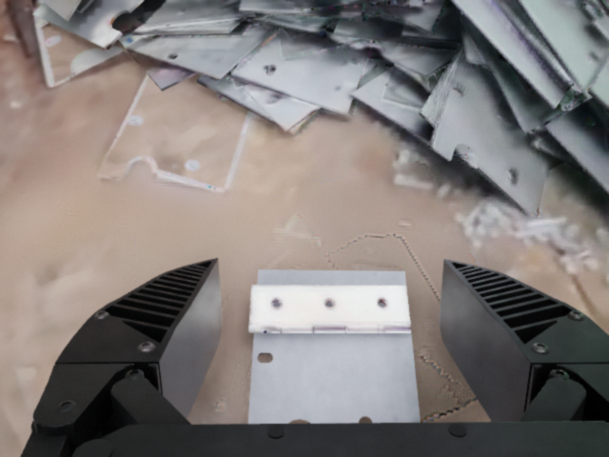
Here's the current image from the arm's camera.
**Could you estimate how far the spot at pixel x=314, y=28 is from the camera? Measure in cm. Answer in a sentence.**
The camera is 24.2 centimeters from the spot at pixel x=314, y=28.

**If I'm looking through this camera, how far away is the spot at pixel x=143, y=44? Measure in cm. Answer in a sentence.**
Its depth is about 27.1 centimeters.

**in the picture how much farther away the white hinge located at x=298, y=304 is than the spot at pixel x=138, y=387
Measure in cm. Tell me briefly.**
About 9.0 centimeters.

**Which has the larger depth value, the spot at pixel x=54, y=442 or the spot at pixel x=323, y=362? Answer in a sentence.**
I think the spot at pixel x=323, y=362.

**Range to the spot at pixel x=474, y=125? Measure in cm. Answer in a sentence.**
It's 21.9 centimeters away.

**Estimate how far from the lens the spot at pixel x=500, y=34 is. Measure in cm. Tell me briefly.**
Roughly 20.6 centimeters from the viewpoint.

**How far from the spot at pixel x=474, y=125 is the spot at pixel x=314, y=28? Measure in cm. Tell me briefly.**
Close to 8.6 centimeters.

